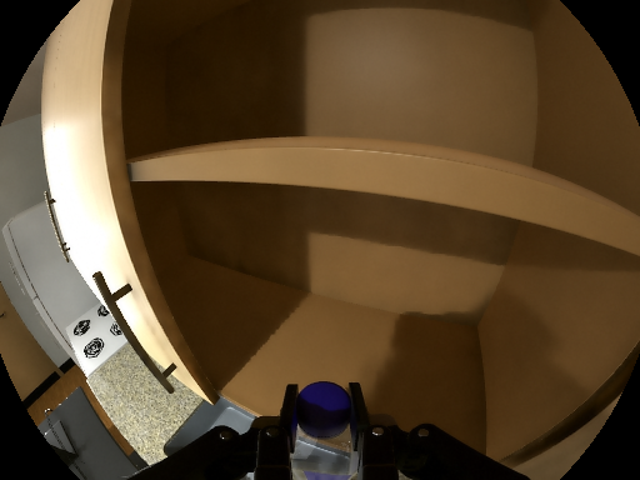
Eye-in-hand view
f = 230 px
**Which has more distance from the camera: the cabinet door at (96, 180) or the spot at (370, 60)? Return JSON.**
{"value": "spot at (370, 60)"}

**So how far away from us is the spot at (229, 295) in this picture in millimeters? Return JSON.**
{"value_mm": 495}

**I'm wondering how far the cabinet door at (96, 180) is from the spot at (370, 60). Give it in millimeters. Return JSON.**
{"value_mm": 383}

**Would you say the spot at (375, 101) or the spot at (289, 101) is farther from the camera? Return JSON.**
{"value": "spot at (289, 101)"}

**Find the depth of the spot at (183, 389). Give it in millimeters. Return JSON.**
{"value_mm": 770}

